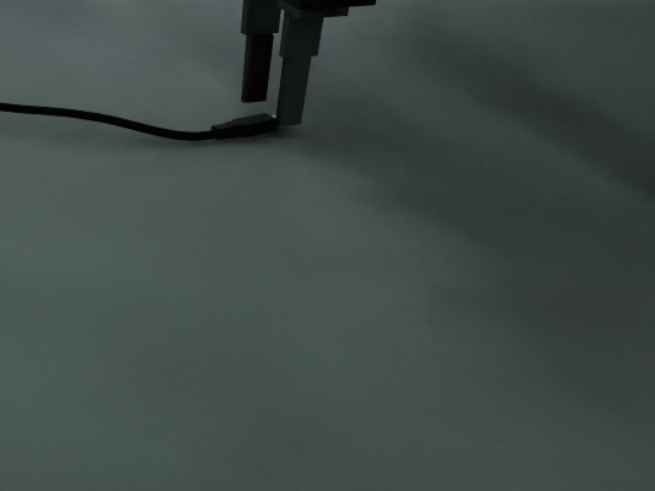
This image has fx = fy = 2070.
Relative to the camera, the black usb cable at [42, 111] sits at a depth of 1.3 m.
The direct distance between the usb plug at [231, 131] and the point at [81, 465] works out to 0.4 m.
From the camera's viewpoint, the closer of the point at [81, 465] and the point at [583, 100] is the point at [81, 465].
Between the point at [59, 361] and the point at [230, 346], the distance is 0.1 m.
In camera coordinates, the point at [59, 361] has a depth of 1.0 m.
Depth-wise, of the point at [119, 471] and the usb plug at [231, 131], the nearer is the point at [119, 471].
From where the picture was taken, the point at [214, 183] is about 1.3 m away.
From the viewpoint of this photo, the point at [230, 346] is 1.1 m away.
